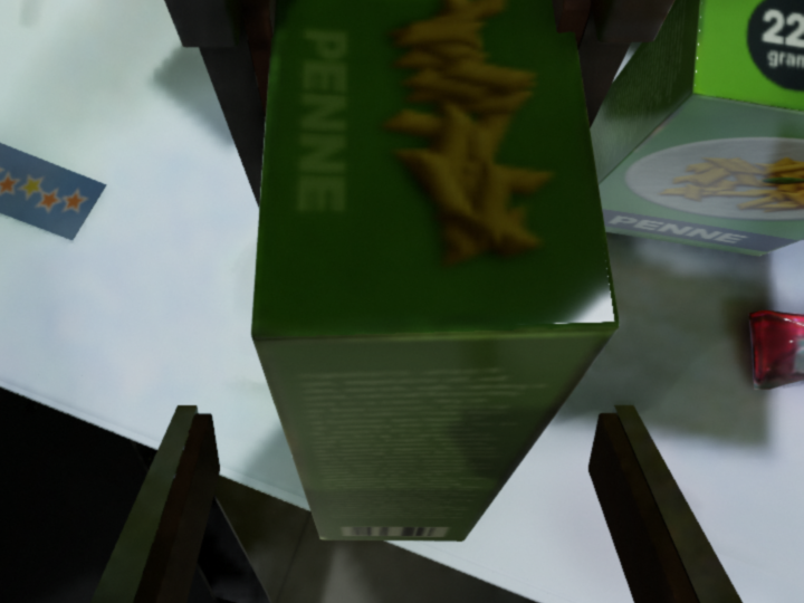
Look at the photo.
Give me the side offset to the blue printed strip at 29,178, measured from the fingertips.
[A] left 16.8 centimeters [B] right 16.8 centimeters
A
Where is pixel 12,80 vertically relative to where my hand is pointing, in the wrist camera image, in cm?
up 0.6 centimeters
Advance the TCP 9 centimeters along its approach direction: would it remain short of the blue printed strip at 29,178?
[A] No [B] Yes
B
how much further forward from the jaw tips to pixel 12,80
[A] 24.7 centimeters [B] 51.0 centimeters
A
Up or down, and how much, to bring the fingers in line with pixel 669,50 in the wrist camera picture?
[A] down 4.8 centimeters [B] up 4.8 centimeters
B
What distance along the pointing axis separates the jaws from pixel 669,50?
[A] 18.5 centimeters [B] 7.5 centimeters [C] 11.8 centimeters [D] 4.8 centimeters
C
Where is pixel 12,80 left-right relative to the gripper fingers, and how far?
[A] right 18.0 centimeters [B] left 18.0 centimeters
B
